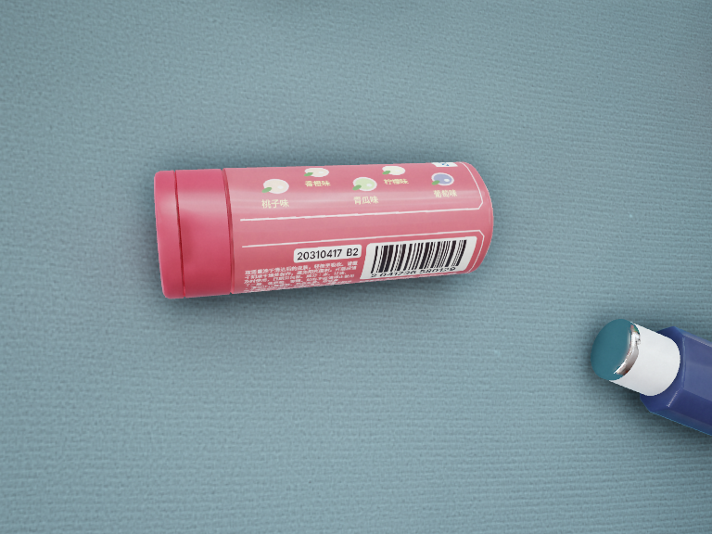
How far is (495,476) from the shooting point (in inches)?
7.85

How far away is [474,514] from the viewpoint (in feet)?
0.643

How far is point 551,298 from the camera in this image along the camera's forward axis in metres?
0.213

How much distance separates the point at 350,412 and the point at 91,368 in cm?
7.5

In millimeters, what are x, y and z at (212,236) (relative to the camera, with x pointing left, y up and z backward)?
(35, 7, -153)

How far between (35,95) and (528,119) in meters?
0.156

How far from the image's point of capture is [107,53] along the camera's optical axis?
18.3 centimetres

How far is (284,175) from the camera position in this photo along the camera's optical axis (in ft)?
0.541

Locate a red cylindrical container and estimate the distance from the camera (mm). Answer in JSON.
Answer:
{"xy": [412, 221], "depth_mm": 167}

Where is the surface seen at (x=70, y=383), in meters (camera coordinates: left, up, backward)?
(0.078, -0.032, -0.170)

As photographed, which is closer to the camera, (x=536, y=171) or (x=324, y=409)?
(x=324, y=409)

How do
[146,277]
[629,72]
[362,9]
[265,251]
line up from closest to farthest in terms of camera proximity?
[265,251], [146,277], [362,9], [629,72]

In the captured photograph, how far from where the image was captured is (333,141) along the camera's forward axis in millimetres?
198

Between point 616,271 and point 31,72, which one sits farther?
point 616,271

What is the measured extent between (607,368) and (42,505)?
0.170 meters

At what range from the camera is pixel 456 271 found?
183mm

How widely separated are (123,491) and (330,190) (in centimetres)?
10.0

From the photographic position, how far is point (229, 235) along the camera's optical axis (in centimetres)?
15.4
